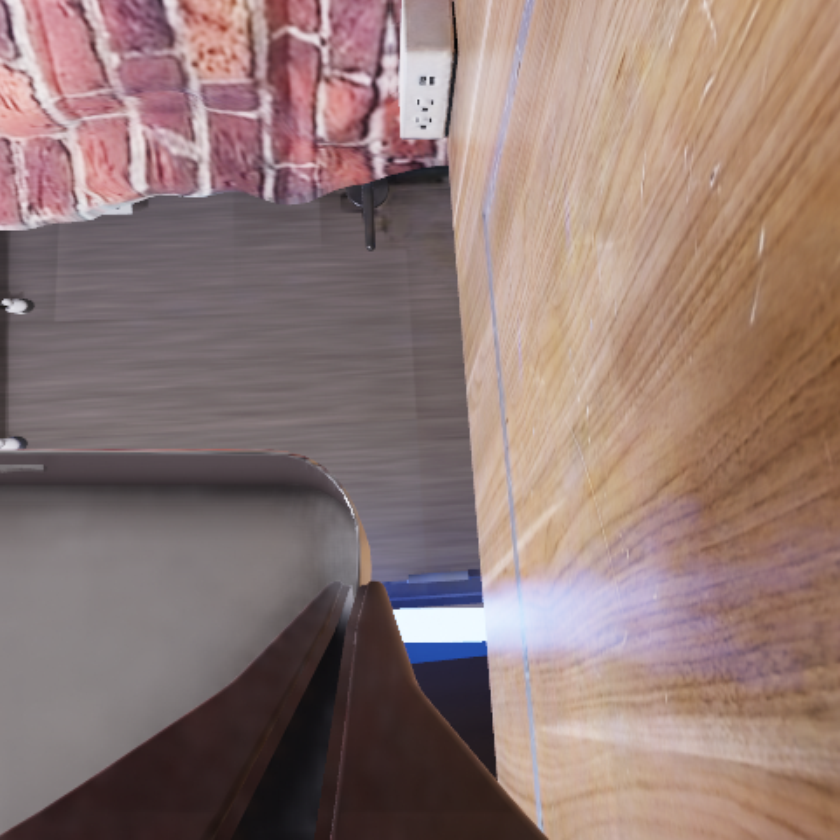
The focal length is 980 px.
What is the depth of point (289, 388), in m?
2.094
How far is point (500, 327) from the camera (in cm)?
66.8
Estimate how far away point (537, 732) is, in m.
0.586
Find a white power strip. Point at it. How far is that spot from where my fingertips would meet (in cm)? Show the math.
Where the fingertips would meet: pixel (355, 605), depth: about 12.3 cm
White power strip: pixel (426, 16), depth: about 85.9 cm
Forward = object depth - fingertip depth = 85.9 - 12.3 = 73.6 cm
Right of the fingertips: about 0.4 cm
Down from the fingertips: about -31.5 cm
Distance = sqrt(forward^2 + right^2 + down^2) = sqrt(73.6^2 + 0.4^2 + (-31.5)^2) = 80.1 cm
